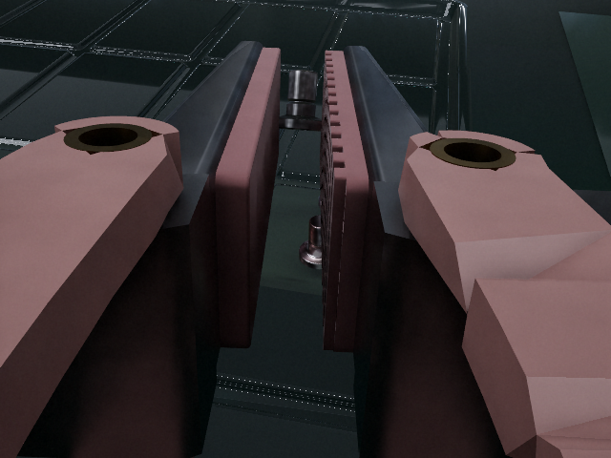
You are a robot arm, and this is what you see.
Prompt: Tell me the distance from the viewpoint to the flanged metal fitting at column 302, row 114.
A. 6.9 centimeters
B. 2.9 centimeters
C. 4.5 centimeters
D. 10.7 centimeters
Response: D

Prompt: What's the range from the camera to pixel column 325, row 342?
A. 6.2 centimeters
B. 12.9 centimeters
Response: A

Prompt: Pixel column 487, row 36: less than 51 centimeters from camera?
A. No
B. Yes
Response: B

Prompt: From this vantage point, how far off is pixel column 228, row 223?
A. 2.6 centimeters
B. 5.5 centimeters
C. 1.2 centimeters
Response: B

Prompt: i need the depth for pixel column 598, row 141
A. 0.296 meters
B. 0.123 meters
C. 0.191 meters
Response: C

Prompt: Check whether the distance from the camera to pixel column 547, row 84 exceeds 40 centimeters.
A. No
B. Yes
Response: A

